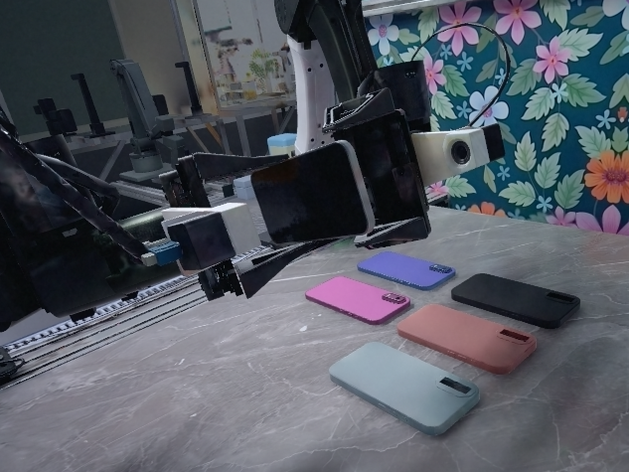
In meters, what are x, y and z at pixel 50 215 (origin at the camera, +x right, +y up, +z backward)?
(-0.180, 0.013, -0.375)

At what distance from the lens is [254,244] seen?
0.339 meters

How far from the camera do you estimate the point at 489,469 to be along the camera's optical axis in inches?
14.55

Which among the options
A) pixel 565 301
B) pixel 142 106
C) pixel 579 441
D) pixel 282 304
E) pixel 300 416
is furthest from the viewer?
pixel 142 106

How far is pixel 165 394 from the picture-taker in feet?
1.809

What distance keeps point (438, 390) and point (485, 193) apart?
2.154ft

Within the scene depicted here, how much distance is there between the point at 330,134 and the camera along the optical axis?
825mm

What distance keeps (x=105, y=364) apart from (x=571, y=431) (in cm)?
52.9

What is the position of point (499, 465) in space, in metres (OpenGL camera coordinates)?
(0.146, -0.182, -0.371)

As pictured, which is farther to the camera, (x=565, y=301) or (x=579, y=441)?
(x=565, y=301)

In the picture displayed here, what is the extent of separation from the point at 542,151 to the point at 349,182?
66.6cm

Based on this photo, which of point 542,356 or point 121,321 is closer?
point 542,356

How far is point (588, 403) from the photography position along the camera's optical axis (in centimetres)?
41.5

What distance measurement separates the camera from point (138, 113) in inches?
58.29

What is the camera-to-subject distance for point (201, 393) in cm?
54.1

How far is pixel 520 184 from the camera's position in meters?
0.954

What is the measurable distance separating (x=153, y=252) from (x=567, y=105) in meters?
0.783

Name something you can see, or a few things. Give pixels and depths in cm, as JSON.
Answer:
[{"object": "black phone case", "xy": [516, 300], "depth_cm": 58.9}, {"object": "pink phone case", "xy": [469, 340], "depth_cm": 52.7}, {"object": "light blue phone case", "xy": [357, 372], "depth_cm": 50.8}]
